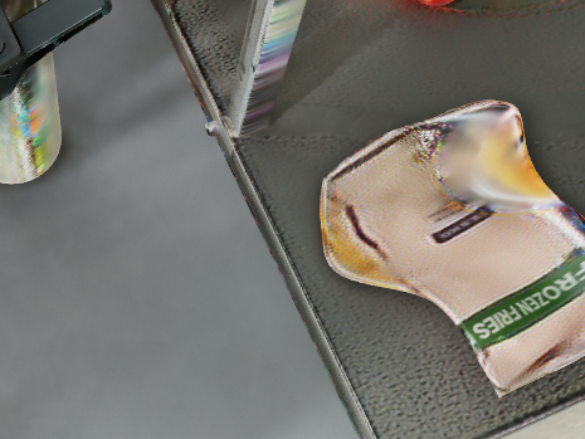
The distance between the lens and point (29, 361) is 86 cm.
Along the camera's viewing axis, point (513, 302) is 87 cm out.
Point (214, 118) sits 93 cm from the camera.
